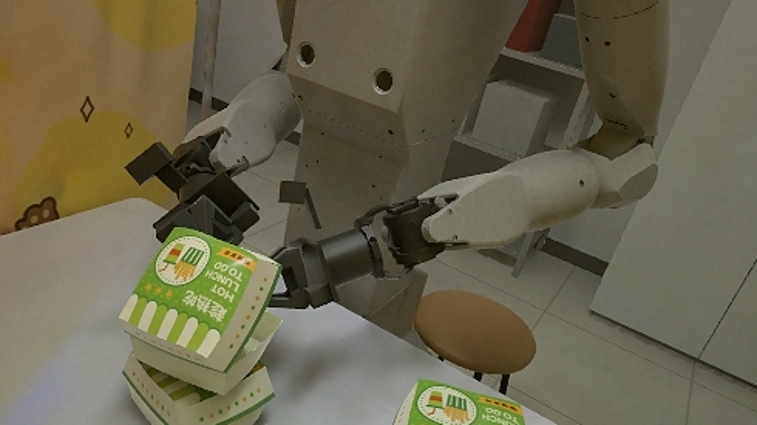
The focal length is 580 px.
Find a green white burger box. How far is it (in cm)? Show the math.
Pixel: (189, 311)
Endpoints: (172, 375), (237, 245)
Size in the image = sqrt((237 - 172)^2 + (375 - 245)^2) = 145 px
Physical size: about 14.5 cm
Distance from the camera = focal length * physical size / size in the image = 580 * 14.5 / 145 = 58.0 cm
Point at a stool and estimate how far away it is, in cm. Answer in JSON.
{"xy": [473, 323], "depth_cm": 142.9}
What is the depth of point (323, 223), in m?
0.908
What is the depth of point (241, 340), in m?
0.542
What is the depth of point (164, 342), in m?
0.530
